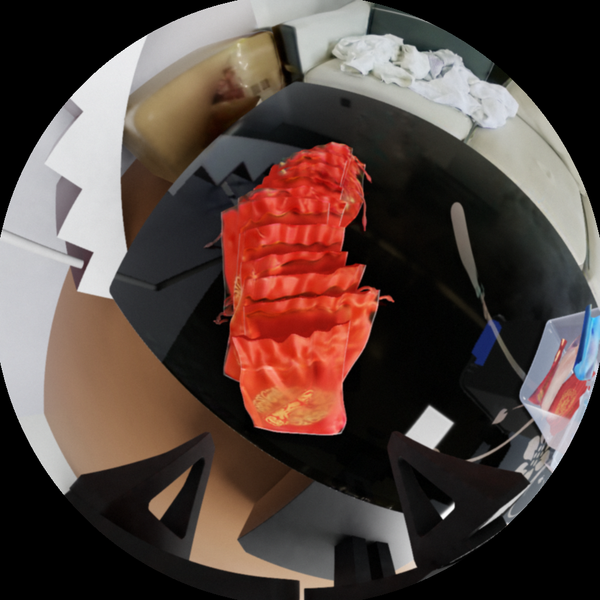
the red drawstring pouch seen at (310,378) approach depth from the jaw tips - 3 in
gripper aim correction toward point (498,193) - 13 in right; 9 in up
in-plane offset from the tool axis to point (405,146) - 7 in right; 12 in up
hand lateral shift for point (419,422) - 5 in right
point (498,193) along-axis offset from the jaw tips - 6 in
